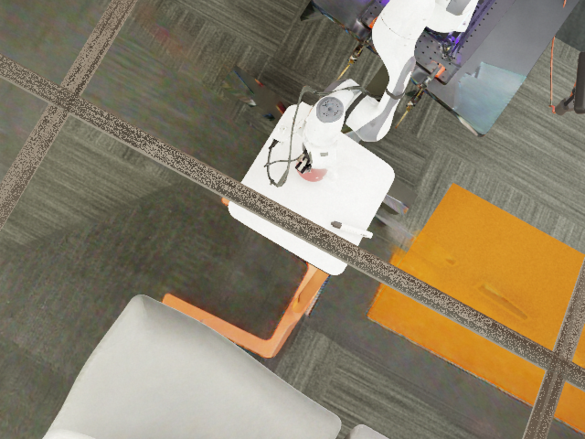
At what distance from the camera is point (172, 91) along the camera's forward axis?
4889mm

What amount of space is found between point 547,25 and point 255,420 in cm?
145.5

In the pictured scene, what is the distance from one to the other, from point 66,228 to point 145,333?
2.190 ft

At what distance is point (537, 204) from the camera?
5154 millimetres

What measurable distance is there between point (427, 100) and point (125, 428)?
1.820 meters

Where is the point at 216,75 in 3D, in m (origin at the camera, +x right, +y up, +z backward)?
(-0.249, 0.471, -4.966)

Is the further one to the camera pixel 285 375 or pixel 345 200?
pixel 285 375

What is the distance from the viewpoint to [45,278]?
4.485 m

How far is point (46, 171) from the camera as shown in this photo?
15.191 ft

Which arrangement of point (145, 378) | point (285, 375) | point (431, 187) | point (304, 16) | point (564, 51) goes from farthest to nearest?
point (564, 51) → point (431, 187) → point (285, 375) → point (304, 16) → point (145, 378)

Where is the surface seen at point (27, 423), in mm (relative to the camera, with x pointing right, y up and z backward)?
(-747, -576, -4286)

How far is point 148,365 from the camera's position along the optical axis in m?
4.008

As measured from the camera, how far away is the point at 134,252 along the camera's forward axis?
461.0cm

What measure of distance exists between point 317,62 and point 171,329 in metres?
1.397

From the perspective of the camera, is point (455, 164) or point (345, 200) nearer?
point (345, 200)

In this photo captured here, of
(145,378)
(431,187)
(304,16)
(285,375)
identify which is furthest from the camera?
(431,187)

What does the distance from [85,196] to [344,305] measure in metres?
0.873

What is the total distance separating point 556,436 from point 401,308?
633mm

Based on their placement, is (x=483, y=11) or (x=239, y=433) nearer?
(x=239, y=433)

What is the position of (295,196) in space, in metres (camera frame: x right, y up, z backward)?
(0.009, 0.063, -4.120)

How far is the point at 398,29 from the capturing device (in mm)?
3671

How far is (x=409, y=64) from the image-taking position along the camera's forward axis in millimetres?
3730

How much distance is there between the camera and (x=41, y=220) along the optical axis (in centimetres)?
455.8
